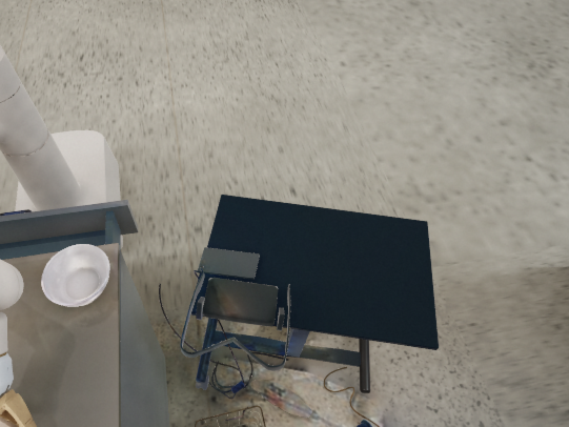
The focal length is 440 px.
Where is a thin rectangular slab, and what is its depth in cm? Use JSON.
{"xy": [236, 262], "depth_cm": 114.6}
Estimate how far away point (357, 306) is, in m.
1.088
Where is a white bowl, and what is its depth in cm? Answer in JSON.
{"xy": [85, 278], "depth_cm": 90.7}
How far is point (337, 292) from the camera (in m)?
1.109
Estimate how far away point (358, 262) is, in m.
1.163
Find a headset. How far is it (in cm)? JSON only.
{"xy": [224, 293], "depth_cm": 104.5}
